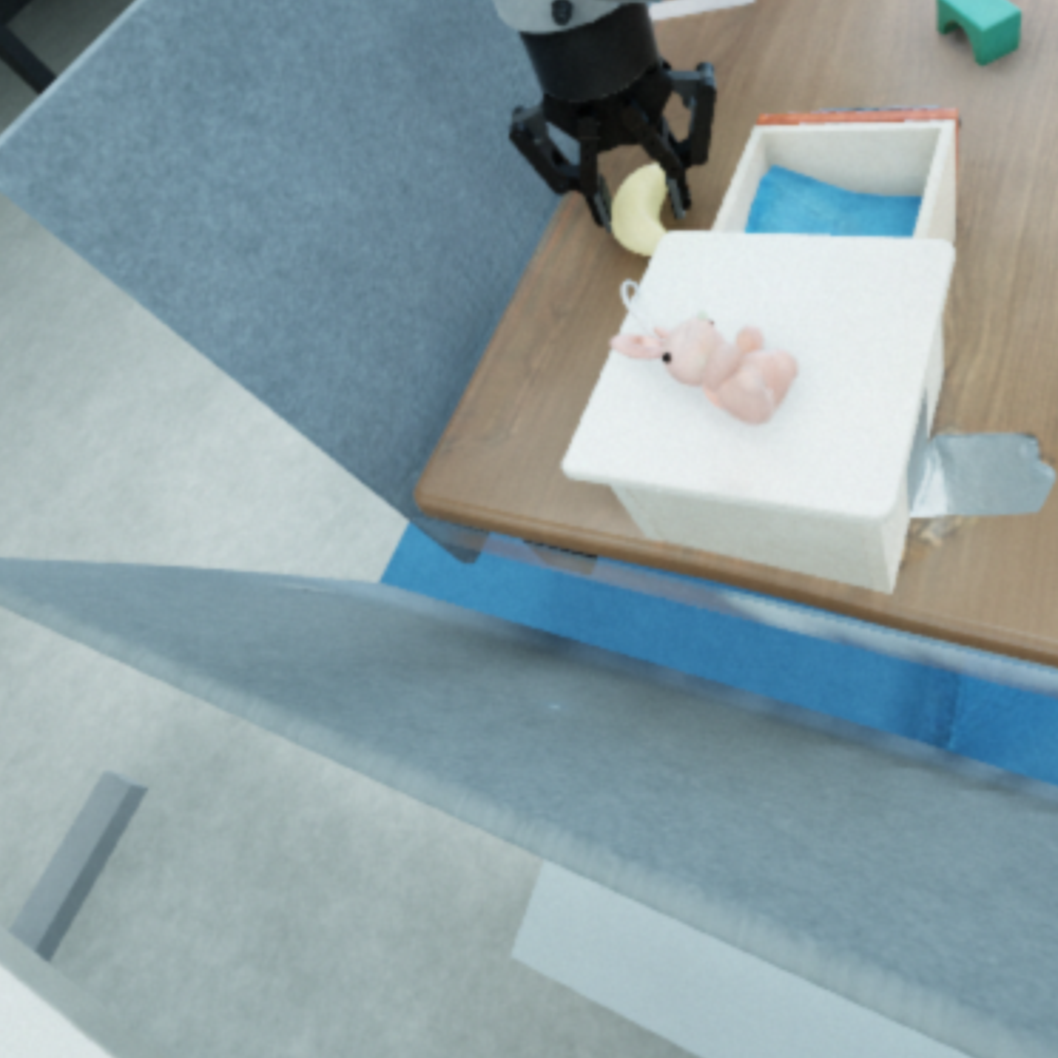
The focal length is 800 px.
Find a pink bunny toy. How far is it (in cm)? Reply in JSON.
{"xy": [772, 371], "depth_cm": 33.9}
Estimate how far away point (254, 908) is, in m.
1.11
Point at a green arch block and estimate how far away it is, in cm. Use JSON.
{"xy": [994, 24], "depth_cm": 54.2}
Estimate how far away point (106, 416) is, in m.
1.86
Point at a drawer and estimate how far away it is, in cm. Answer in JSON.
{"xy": [885, 163], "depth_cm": 46.2}
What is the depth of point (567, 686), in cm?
41.0
